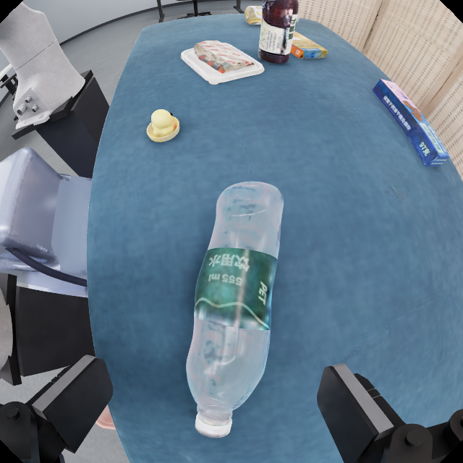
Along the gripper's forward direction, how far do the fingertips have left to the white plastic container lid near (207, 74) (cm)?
25.8 cm.
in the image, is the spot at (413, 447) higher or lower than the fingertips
Lower.
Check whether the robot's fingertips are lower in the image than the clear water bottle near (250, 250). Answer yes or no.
Yes.
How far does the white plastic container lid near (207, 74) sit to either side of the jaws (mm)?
Left: 36 mm.
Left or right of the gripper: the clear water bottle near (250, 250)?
Right.
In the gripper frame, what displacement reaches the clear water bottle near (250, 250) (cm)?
Right: 2.2 cm, up: 4.1 cm, forward: 8.6 cm.
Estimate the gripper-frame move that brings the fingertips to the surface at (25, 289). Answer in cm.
Left: 30.5 cm, down: 3.5 cm, forward: 13.9 cm.
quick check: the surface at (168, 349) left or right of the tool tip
Left.
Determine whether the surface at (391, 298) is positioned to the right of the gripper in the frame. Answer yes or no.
Yes.
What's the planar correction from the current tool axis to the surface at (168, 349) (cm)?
Left: 5.4 cm, down: 6.3 cm.
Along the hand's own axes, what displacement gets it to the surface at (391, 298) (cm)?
Right: 19.7 cm, down: 2.6 cm, forward: 12.6 cm.
